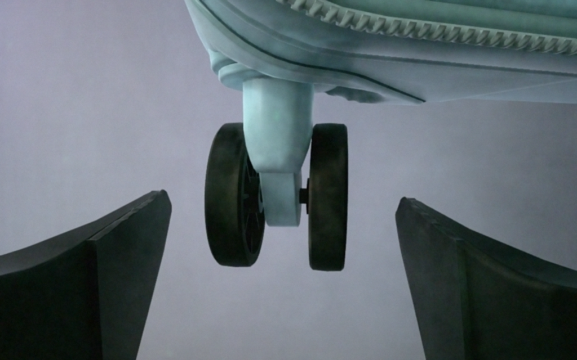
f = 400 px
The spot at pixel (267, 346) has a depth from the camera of 0.409 metres.
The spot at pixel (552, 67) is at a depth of 0.065 metres.
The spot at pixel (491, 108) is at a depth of 0.376 metres.
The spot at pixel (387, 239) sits 0.394 metres from the camera.
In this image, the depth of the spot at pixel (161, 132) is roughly 0.380 metres.
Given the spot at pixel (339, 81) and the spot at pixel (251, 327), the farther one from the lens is the spot at pixel (251, 327).
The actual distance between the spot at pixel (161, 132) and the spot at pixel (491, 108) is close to 0.312 metres.
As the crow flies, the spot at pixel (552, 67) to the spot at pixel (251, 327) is 0.389 metres.
